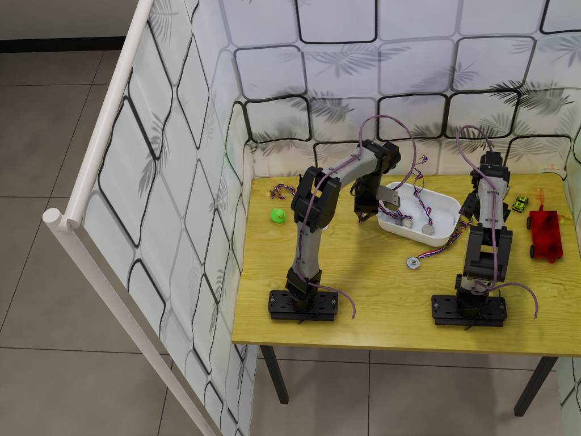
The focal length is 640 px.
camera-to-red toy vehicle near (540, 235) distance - 1.9 m
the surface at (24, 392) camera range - 2.6 m
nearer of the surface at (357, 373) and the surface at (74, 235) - The surface at (74, 235)
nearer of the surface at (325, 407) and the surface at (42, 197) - The surface at (325, 407)
